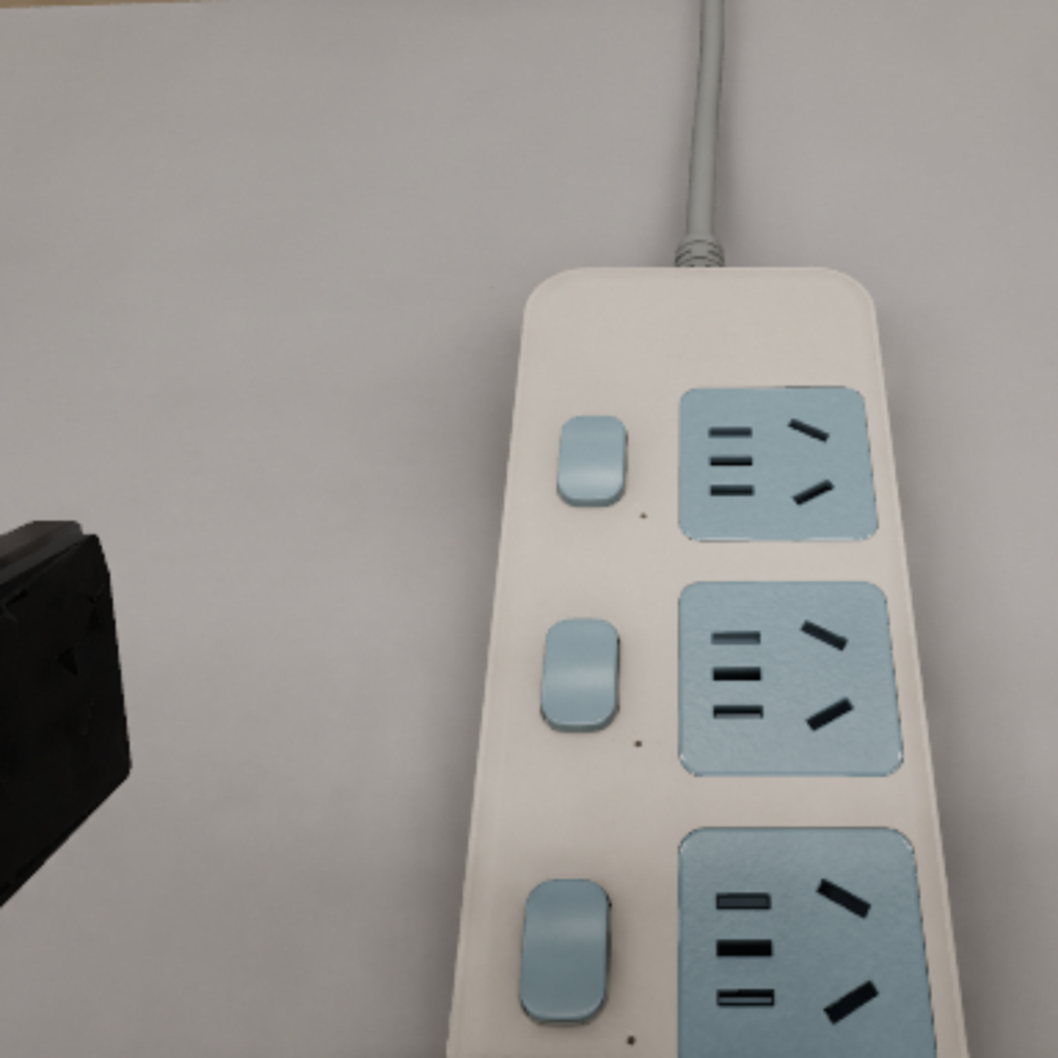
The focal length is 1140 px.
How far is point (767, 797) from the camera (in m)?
0.168
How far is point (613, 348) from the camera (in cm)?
21.6
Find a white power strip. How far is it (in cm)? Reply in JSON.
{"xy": [734, 877], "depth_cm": 16.1}
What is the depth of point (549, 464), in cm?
20.1
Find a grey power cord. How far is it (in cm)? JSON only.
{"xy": [703, 205], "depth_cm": 25.4}
